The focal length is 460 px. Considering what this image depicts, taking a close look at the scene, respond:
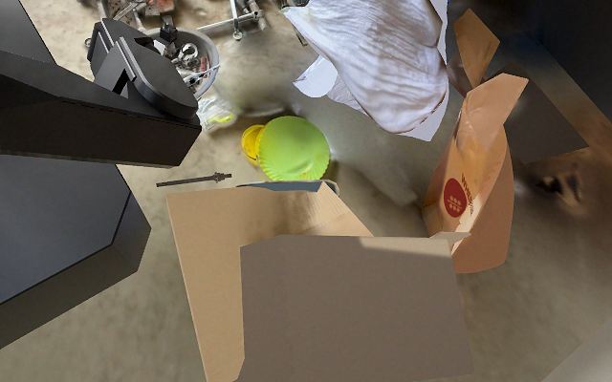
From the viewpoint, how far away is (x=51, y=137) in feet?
1.48

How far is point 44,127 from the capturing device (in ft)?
1.44

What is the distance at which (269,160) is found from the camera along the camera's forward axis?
102.2cm

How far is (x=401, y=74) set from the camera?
0.88m

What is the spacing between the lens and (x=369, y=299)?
70.3 centimetres

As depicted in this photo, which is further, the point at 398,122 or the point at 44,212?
the point at 398,122

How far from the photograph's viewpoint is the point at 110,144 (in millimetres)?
510

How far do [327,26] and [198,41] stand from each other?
1.068 feet

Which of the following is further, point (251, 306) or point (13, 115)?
point (251, 306)

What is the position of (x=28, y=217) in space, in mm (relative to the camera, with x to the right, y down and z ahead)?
(-408, 39, 683)

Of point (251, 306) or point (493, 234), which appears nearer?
point (251, 306)

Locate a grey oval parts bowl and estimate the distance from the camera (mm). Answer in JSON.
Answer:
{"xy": [213, 60], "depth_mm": 1011}

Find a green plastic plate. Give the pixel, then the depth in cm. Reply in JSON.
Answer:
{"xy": [278, 156], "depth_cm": 104.3}

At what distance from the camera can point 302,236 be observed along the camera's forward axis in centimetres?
69.6

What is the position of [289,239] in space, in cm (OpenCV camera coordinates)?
(-2.5, 7.1, 68.5)

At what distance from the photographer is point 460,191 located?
92.1cm

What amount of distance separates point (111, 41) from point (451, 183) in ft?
2.19

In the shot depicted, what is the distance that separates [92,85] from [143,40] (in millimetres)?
339

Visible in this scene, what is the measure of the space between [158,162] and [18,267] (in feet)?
0.89
